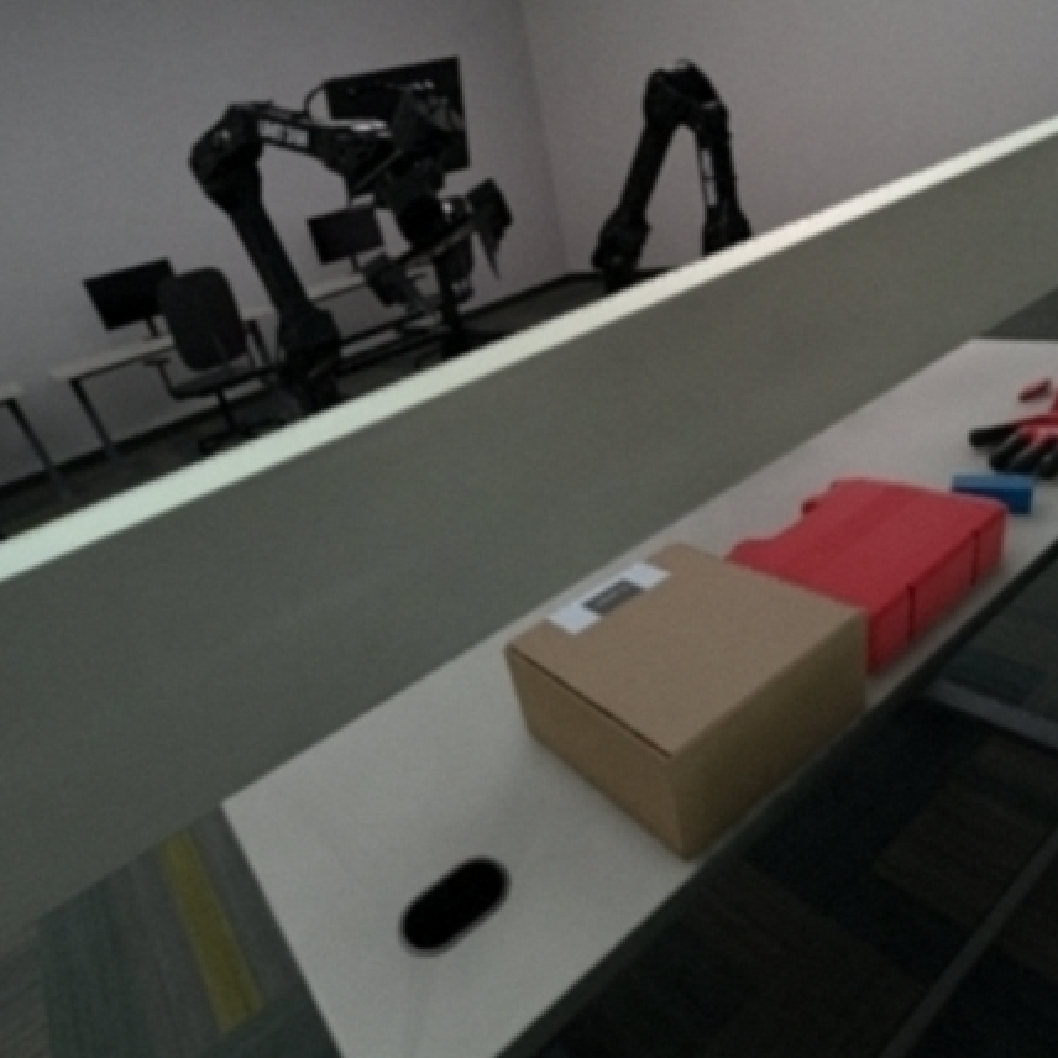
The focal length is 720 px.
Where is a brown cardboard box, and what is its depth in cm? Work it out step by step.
Location: (606, 678)
Endpoints: (576, 771), (795, 583)
Size in pixels = sqrt((795 - 576)^2 + (771 - 583)^2) = 289 px
Real size: about 26.1 cm
Depth = focal length * real size / size in pixels = 720 * 26.1 / 289 = 65.0 cm
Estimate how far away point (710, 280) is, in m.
0.374
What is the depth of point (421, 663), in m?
0.338
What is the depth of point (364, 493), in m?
0.295
